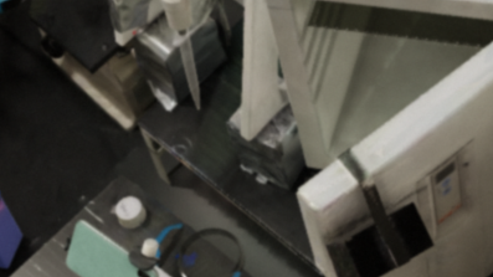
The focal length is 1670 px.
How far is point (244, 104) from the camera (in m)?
2.243
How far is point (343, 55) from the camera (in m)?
2.267
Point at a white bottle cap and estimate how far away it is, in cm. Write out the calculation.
Position in the image: (132, 219)
Edge pixels: (123, 198), (137, 226)
Size in pixels = √((137 − 123)² + (226 − 198)²) = 31 px
Actual size ≈ 4.5 cm
Depth = focal length × actual size / size in pixels = 1670 × 4.5 / 31 = 242.4 cm
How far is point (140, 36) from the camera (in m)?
2.411
